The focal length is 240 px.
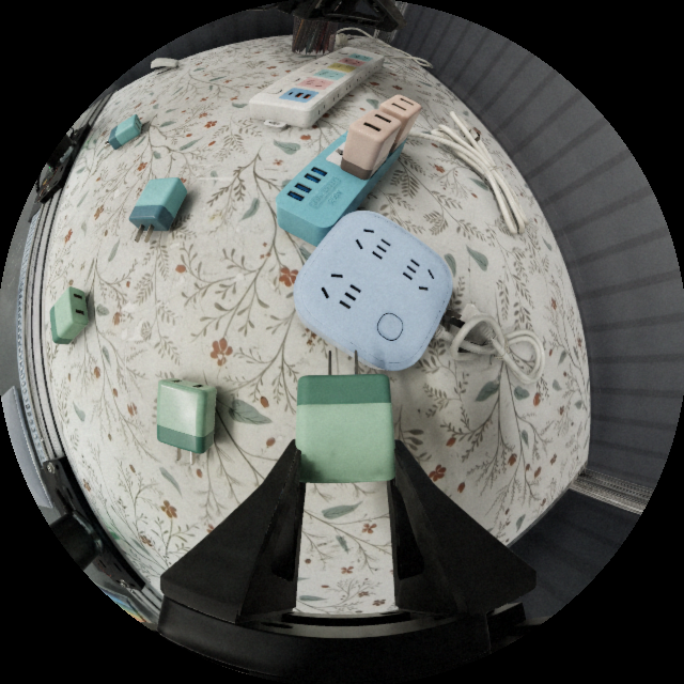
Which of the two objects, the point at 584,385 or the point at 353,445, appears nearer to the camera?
the point at 353,445

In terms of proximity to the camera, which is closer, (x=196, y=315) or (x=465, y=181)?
(x=196, y=315)

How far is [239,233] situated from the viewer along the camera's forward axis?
0.555ft

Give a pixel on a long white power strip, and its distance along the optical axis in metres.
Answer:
(310, 84), 0.160 metres

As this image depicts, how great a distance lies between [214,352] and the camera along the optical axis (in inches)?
6.31

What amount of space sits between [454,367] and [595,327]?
33.1 centimetres

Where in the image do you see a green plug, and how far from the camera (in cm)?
(345, 444), 8.6 cm

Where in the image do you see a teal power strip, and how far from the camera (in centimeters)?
(321, 208), 14.8 centimeters

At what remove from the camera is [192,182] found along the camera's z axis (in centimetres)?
16.4

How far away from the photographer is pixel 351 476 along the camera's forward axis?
0.080m

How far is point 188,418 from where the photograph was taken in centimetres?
12.8

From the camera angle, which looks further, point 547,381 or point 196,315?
point 547,381

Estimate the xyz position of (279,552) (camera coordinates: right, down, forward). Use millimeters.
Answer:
(-24, 82, 65)

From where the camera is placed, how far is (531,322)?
211mm

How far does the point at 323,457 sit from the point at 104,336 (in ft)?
0.740

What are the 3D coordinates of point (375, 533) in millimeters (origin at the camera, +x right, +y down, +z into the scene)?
(31, 175, 167)

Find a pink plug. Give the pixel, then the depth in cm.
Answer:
(371,141), 11.5 cm

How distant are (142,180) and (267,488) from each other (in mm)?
315

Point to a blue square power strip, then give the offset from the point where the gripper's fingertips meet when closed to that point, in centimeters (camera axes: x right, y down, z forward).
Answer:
(405, 286), offset (4.1, -8.5, 5.6)

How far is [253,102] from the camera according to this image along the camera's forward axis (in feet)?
0.491

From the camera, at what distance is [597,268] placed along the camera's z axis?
20.3 centimetres

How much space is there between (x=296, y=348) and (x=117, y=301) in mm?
179
